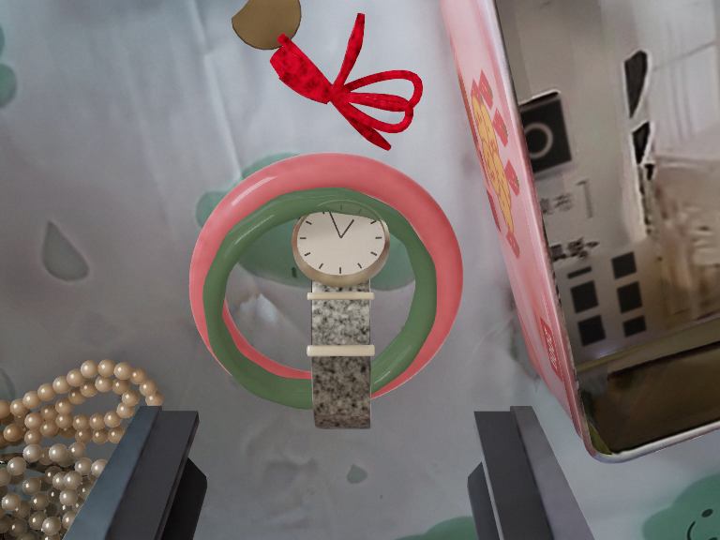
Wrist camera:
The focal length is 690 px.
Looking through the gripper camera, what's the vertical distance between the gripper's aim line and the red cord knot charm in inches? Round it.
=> 3 up
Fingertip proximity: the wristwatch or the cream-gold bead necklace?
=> wristwatch
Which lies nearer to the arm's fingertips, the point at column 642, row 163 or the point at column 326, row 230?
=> point at column 326, row 230
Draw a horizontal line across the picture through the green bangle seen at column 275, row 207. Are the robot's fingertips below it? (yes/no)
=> yes
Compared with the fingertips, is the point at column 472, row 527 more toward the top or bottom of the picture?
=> bottom
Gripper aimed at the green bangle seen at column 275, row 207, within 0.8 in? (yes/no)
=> no
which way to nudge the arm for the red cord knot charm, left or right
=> left
